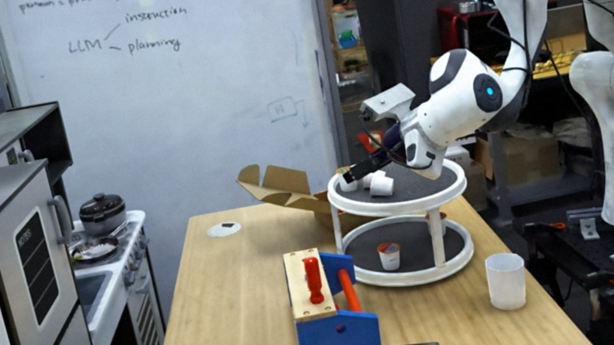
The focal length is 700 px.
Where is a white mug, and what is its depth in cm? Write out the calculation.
Location: (510, 279)
Endpoints: (503, 253), (509, 309)
Size in the image = sqrt((509 - 503)**2 + (309 - 253)**2) = 56 px
Real size ~ 10.6 cm
Distance from the camera = focal length * real size / size in the image = 700 * 10.6 / 56 = 132.5 cm
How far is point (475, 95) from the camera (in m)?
1.152
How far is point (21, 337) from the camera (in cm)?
110.5
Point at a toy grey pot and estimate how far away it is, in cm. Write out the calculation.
Location: (93, 224)
Endpoints: (83, 224), (126, 212)
Size in the image = sqrt((126 - 83)**2 + (224 - 212)**2) = 45 px
Real size ~ 11.8 cm
Distance from the camera = focal length * real size / size in the image = 700 * 11.8 / 45 = 183.6 cm
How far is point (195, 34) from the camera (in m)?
2.371
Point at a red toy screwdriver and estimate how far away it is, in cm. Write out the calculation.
Location: (313, 262)
Endpoints: (310, 257), (317, 303)
Size in the image = sqrt((317 - 310)**2 + (303 - 257)**2) = 47 px
Real size ~ 8.2 cm
Distance from the camera = focal length * real size / size in the image = 700 * 8.2 / 47 = 122.1 cm
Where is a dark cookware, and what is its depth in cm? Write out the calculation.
Location: (91, 207)
Endpoints: (80, 210), (120, 196)
Size in the image = sqrt((120 - 80)**2 + (210 - 196)**2) = 42 px
Real size ~ 11.2 cm
Distance from the camera = focal length * real size / size in the image = 700 * 11.2 / 42 = 186.7 cm
